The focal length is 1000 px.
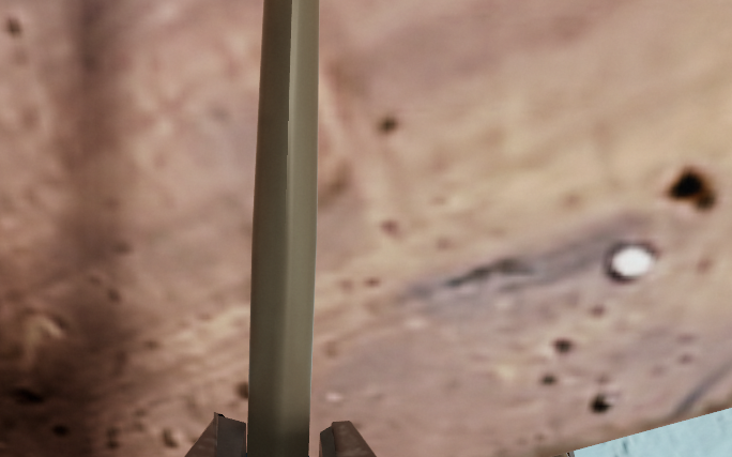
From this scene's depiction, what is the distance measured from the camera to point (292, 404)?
0.431ft

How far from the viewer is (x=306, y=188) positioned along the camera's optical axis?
0.383 feet

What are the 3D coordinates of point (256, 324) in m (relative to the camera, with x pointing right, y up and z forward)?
(-0.014, -0.012, 0.126)

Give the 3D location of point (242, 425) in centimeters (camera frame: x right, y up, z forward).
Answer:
(-1.7, -2.8, 13.8)

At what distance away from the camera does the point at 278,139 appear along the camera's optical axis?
11.2 centimetres

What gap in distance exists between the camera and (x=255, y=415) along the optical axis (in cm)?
13.3

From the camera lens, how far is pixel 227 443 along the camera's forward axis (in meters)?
0.12

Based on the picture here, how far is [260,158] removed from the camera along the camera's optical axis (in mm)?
115

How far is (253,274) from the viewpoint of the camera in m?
0.12

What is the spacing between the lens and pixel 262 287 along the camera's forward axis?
0.12 metres

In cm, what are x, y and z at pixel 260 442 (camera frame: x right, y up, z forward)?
(-1.4, -2.9, 13.5)

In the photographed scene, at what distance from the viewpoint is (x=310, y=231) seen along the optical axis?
12.0 cm
